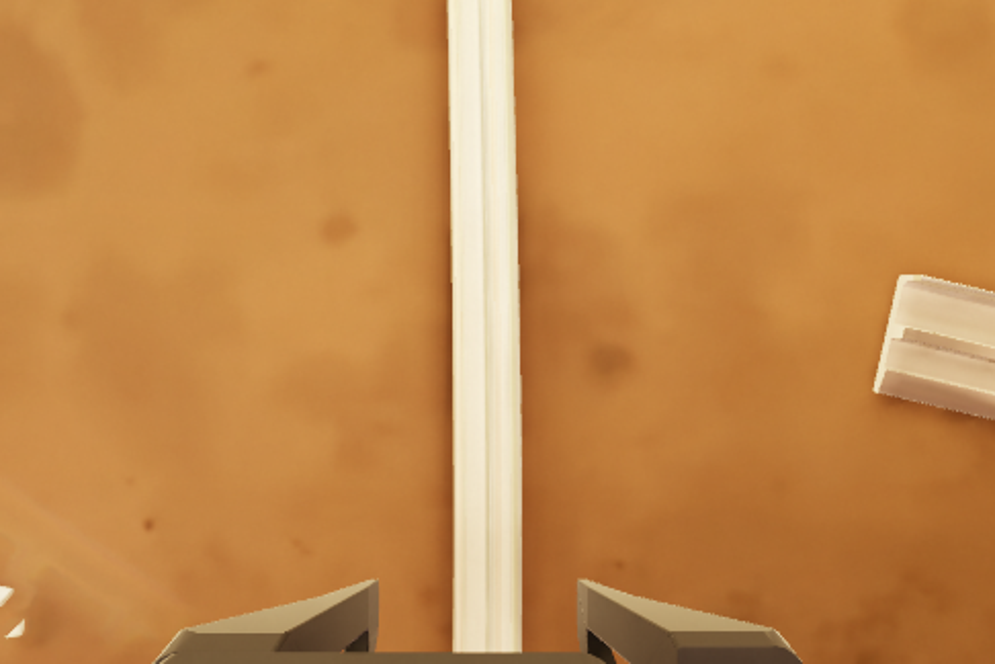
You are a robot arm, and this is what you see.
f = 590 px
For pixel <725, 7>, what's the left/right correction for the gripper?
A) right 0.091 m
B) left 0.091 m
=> A
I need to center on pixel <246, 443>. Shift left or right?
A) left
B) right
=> A
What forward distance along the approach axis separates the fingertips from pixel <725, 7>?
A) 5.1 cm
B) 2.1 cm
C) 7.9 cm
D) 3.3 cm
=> A
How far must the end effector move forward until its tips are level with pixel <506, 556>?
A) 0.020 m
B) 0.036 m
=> B
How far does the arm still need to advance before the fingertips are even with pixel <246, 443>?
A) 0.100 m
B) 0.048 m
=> B
